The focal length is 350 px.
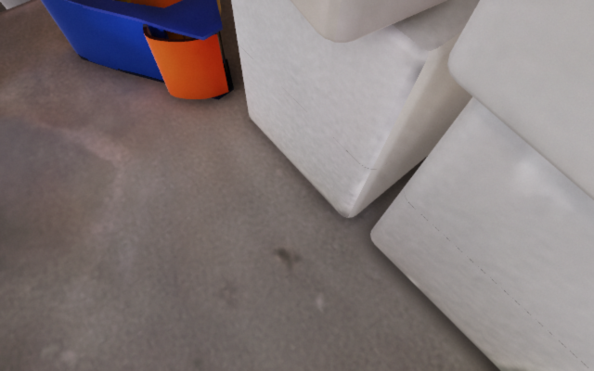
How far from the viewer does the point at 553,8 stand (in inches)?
2.63

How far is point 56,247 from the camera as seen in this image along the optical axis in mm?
228

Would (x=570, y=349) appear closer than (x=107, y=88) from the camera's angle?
Yes

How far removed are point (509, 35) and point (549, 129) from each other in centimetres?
2.4

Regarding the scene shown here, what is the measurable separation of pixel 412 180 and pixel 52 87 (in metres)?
0.292

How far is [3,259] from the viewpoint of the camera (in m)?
0.224

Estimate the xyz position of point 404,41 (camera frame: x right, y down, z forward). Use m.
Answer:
(0.033, -0.045, 0.108)

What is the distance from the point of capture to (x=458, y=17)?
0.110 meters

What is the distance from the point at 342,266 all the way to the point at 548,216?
0.138m

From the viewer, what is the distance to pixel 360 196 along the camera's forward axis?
20.5 cm

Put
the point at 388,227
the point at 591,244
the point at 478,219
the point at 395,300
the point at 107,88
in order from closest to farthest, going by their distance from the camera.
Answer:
the point at 591,244
the point at 478,219
the point at 388,227
the point at 395,300
the point at 107,88

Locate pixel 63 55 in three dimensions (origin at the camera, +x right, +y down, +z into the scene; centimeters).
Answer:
(-20.1, -11.2, 29.7)

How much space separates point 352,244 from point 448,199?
0.340 ft

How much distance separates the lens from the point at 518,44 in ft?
0.249

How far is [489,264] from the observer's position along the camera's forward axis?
0.147 m

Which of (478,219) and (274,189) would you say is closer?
(478,219)

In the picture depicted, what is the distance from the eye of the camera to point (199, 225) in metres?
0.238

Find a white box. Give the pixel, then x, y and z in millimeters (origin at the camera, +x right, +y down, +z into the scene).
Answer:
(476, 309), at (93, 64, 180)
